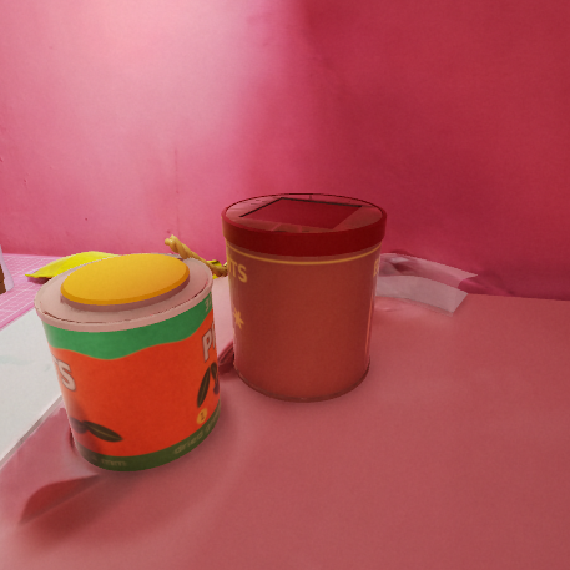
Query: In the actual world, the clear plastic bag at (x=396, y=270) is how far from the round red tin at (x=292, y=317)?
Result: The actual distance between the clear plastic bag at (x=396, y=270) and the round red tin at (x=292, y=317) is close to 22.6 cm.
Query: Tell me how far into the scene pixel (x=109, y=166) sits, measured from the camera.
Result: The depth of pixel (x=109, y=166) is 53.0 cm.
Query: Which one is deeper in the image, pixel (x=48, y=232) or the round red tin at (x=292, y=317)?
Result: Out of the round red tin at (x=292, y=317) and pixel (x=48, y=232), the one further from the camera is pixel (x=48, y=232).
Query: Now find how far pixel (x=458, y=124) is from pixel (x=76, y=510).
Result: Going straight from pixel (x=76, y=510) to pixel (x=458, y=124) covers 50.2 cm.
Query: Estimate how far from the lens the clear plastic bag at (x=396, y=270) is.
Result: The z-distance from the camera to the clear plastic bag at (x=396, y=270) is 46.1 cm.
